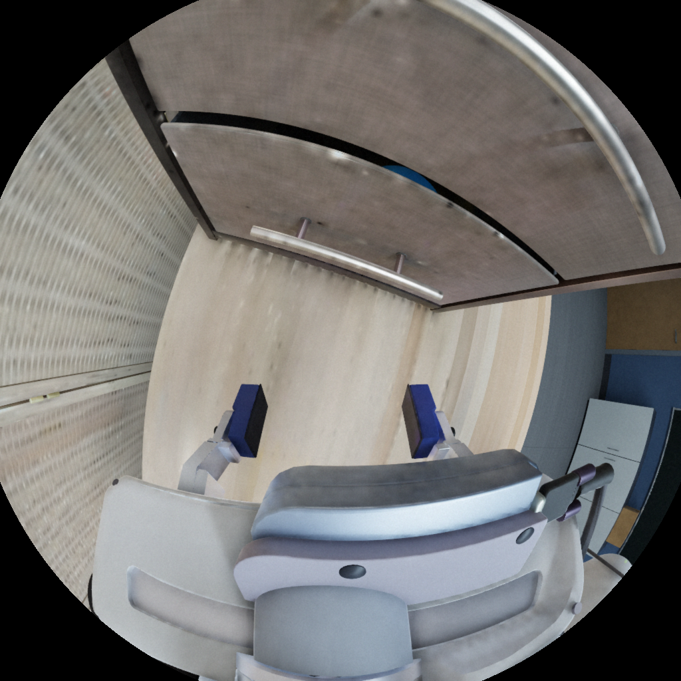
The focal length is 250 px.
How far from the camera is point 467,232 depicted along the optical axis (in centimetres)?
15.8

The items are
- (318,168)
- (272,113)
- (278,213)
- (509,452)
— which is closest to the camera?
(509,452)

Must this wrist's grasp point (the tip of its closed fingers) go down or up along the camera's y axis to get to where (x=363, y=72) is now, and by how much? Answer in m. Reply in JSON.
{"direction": "up", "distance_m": 0.141}

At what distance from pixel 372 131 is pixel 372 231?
0.357 feet

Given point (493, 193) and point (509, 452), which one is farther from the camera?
point (493, 193)

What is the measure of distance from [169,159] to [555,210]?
0.904 ft

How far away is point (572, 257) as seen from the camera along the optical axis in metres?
0.12

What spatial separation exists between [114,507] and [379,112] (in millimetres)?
208

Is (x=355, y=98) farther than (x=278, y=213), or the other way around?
(x=278, y=213)

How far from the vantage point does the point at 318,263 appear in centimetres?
32.9

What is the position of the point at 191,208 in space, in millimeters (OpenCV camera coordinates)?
(-169, -149, 226)

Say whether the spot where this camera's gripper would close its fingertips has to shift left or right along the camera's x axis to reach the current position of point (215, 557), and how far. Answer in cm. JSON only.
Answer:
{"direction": "left", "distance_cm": 3.7}

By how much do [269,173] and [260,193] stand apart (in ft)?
0.11

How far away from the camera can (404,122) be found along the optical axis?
0.283 feet

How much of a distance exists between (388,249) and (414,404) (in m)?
0.17

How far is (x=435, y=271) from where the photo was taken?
24.6 cm

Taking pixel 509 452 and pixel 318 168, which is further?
pixel 318 168

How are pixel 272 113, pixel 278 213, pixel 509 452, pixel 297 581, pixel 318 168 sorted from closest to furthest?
1. pixel 297 581
2. pixel 509 452
3. pixel 272 113
4. pixel 318 168
5. pixel 278 213

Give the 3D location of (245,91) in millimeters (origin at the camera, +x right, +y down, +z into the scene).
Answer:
(-48, -126, 78)

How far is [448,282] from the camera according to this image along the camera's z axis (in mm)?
263

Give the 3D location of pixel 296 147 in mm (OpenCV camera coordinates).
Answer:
(-26, -114, 119)

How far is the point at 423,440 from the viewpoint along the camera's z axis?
105mm

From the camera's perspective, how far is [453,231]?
0.539ft

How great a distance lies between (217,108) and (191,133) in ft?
0.10

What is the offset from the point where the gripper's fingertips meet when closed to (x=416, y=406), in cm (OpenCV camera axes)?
(4.1, 0.2, -2.0)

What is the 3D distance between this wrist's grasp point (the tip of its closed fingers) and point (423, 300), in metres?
0.27

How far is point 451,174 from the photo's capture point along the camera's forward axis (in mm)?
112
